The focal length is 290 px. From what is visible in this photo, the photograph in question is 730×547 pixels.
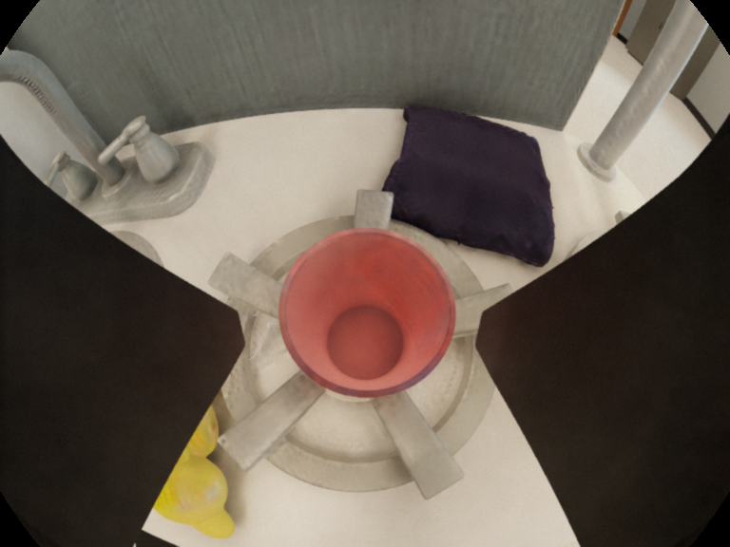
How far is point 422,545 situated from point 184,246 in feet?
0.674

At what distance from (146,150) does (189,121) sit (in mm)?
86

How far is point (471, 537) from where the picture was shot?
9.2 cm

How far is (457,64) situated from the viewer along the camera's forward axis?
0.160 meters

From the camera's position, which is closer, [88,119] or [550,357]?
[550,357]

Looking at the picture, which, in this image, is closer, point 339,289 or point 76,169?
point 339,289

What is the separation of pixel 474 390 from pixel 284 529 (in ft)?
0.360

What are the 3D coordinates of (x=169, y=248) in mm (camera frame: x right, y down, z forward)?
(-121, -16, 153)

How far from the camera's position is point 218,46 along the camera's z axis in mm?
140

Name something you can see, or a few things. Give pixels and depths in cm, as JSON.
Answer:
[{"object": "spout", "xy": [94, 146], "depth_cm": 12.2}, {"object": "purple cloth", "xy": [464, 201], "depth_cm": 15.3}, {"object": "red cup", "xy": [350, 299], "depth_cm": 11.2}, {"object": "tap handle", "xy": [150, 151], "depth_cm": 13.6}]

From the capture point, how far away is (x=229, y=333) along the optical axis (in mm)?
68

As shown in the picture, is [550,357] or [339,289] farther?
[339,289]

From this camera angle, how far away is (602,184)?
0.570ft

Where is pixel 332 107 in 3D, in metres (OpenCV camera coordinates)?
(-0.025, -0.128, 0.201)

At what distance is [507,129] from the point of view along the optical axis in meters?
0.180

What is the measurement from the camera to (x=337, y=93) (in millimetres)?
189

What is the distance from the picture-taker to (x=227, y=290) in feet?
0.384

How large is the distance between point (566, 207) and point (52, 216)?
22.9 centimetres
